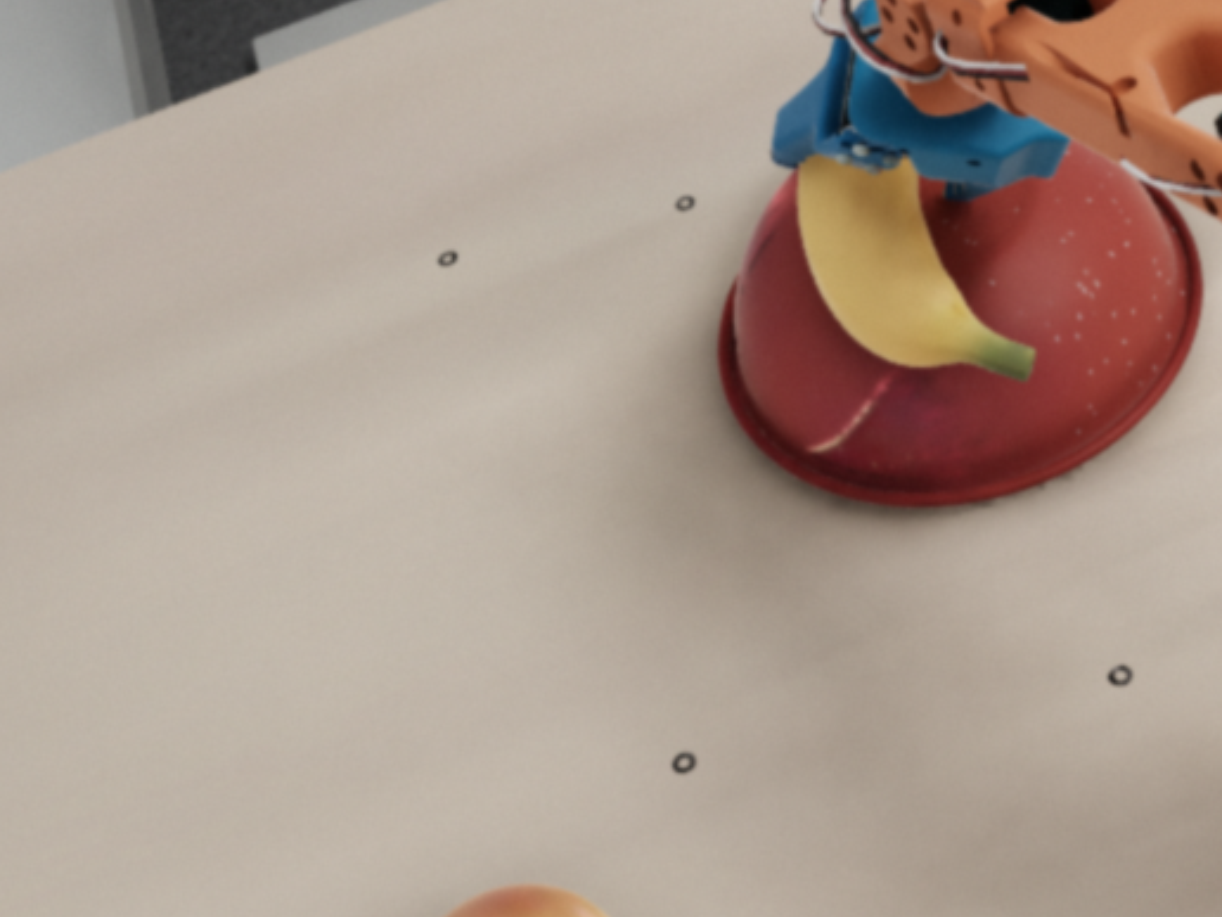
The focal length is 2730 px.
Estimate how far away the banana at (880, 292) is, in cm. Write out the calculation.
Real size ≈ 3.6 cm
Endpoints: (838, 321), (937, 255)
Size in the image = √((937 - 838)² + (321 - 255)²) = 119 px
Depth = focal length · real size / size in the image = 2730 · 3.6 / 119 = 82.6 cm
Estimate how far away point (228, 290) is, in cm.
100.2
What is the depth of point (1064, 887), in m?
0.753
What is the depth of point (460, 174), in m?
1.020
